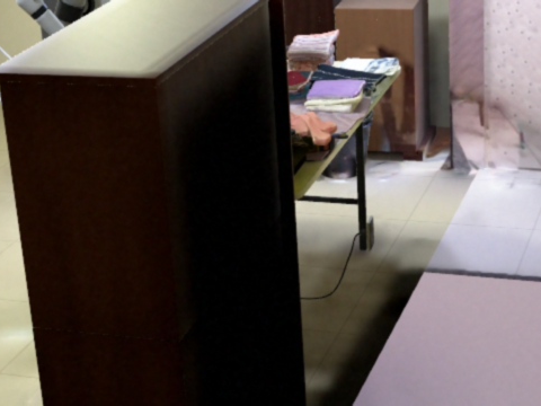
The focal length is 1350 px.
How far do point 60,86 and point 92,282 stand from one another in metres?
0.512

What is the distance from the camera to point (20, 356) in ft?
15.876

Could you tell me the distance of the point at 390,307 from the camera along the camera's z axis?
5.032 metres

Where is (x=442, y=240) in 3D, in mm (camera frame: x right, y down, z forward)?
(708, 156, 5576)

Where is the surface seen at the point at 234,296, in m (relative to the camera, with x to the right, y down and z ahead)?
(-0.099, 0.259, 3.772)

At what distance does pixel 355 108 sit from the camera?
16.055 ft

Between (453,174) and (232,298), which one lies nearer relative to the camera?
(232,298)

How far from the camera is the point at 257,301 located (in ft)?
13.016

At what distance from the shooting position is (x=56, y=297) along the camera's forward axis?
3450 mm

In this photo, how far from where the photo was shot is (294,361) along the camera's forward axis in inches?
170.02

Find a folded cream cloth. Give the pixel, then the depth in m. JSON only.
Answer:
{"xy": [338, 105], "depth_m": 4.858}

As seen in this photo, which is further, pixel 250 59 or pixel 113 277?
pixel 250 59

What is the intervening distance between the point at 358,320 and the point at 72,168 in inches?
75.10

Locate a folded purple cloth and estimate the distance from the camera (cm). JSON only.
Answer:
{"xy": [352, 88], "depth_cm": 490.4}

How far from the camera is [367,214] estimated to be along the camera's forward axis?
5.885 meters

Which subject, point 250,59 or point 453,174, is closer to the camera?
point 250,59

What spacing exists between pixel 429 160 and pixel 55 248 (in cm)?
335.4

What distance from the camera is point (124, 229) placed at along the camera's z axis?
10.865ft

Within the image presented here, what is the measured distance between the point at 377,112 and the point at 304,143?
7.154ft
